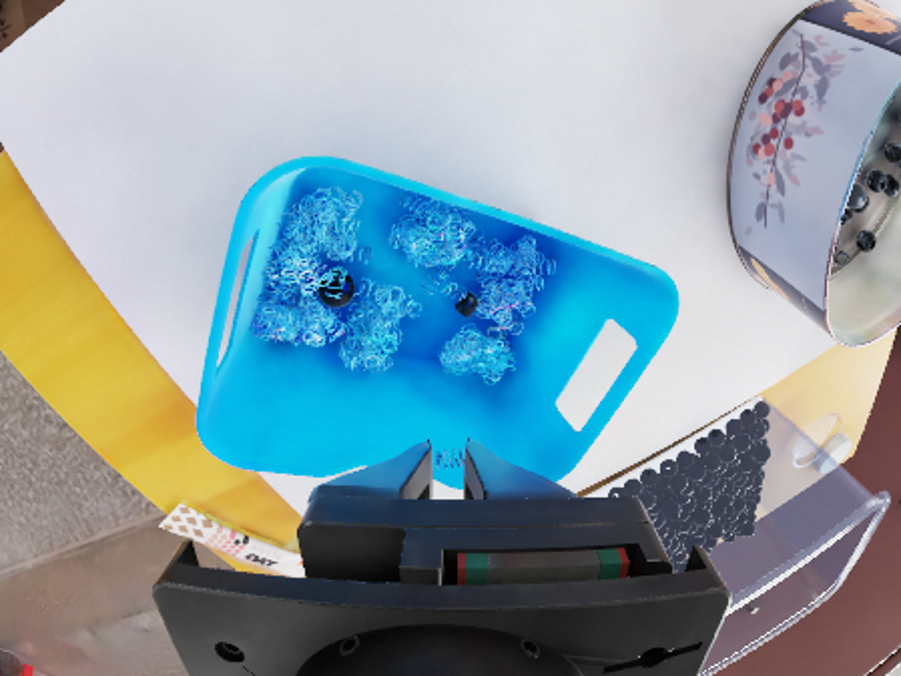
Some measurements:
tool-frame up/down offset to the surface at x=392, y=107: 11.9 cm up
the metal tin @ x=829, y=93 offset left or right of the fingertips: 16.0 cm to the right
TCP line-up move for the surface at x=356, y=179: 3.5 cm to the left and 9.2 cm up
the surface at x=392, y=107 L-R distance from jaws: 2.1 cm to the left
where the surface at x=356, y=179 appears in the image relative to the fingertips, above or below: above
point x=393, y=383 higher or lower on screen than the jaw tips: higher
